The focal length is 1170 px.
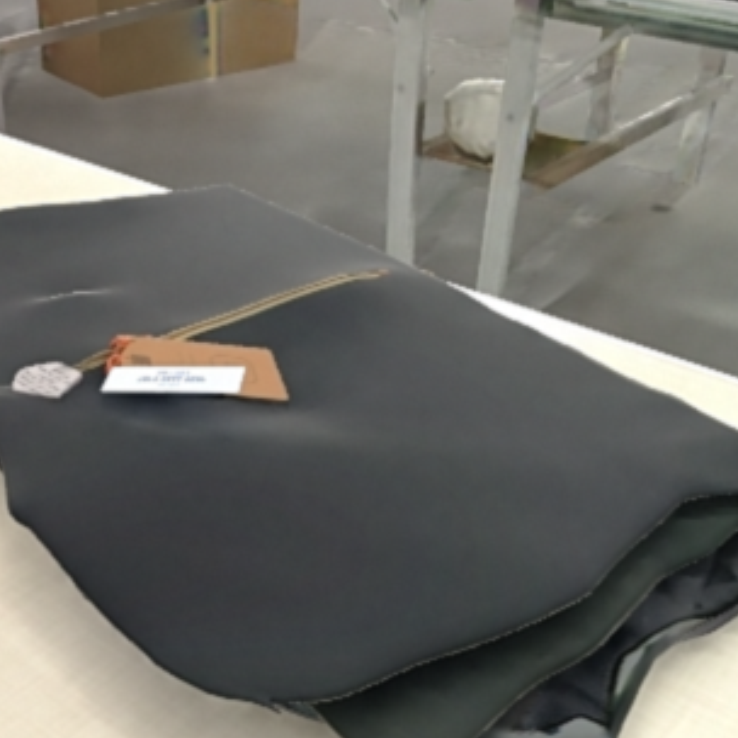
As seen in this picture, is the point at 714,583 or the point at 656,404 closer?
the point at 714,583

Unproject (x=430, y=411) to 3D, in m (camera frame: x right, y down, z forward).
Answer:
(0.038, 0.027, 0.735)

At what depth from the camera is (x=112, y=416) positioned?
0.69 m

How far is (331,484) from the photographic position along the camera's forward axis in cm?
64.9

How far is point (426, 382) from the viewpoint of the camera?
76.8cm

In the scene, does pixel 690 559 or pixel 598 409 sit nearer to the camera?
pixel 690 559

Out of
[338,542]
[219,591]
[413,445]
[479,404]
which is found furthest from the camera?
[479,404]

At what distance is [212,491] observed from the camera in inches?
24.88

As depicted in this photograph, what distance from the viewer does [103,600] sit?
1.788ft

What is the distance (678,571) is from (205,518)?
0.26m

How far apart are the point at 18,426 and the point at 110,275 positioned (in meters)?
0.24

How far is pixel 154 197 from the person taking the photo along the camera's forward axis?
1.03m

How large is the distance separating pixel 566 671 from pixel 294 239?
0.49m

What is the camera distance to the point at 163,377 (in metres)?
0.69

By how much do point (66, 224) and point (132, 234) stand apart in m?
0.06

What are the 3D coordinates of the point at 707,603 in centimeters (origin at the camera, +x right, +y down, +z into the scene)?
(17.7, 12.4, 63.5)

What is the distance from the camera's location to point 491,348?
2.694 ft
